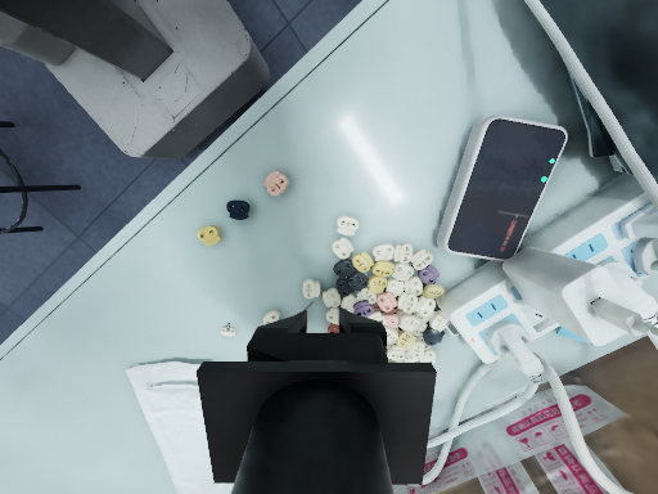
Looking at the white cables located at <558, 387> and the white charger block located at <586, 313>, what sits nearer the lens is the white charger block.
The charger cable located at <640, 171> lies at roughly 9 centimetres from the camera.
The range from the camera to the black rectangular slab located at <469, 227> is 18 centimetres.
Measured point to point, the white charger block located at <586, 313> and the charger cable located at <640, 171> are 9 centimetres apart.
From the viewpoint of this photo, the white power strip located at <472, 318> is 20 centimetres away.
The camera is separated from point <508, 61> by 16 centimetres.
